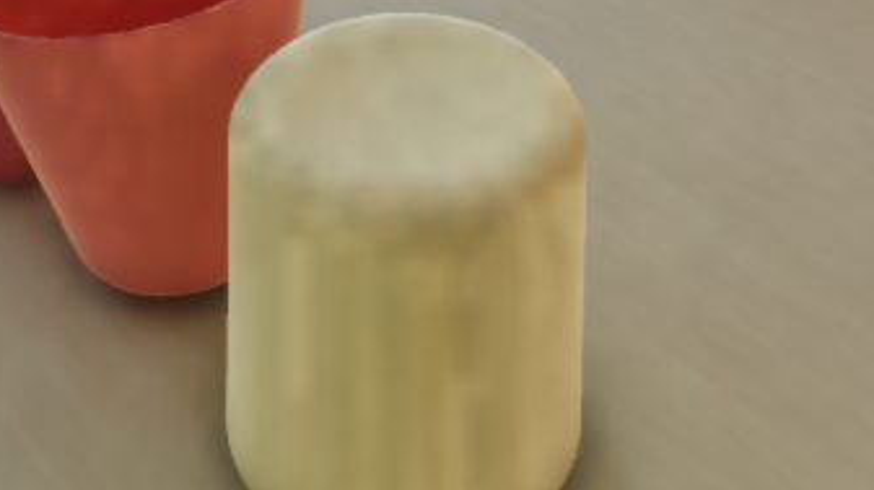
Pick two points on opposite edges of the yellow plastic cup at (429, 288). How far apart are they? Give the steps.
Real size ≈ 5.8 cm
Edge pixels: (228, 287), (583, 290)
Size in pixels = √((583 − 228)² + (290 − 287)²) = 355 px
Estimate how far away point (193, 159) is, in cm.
18.8
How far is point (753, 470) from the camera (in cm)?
19.7
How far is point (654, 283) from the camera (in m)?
0.231
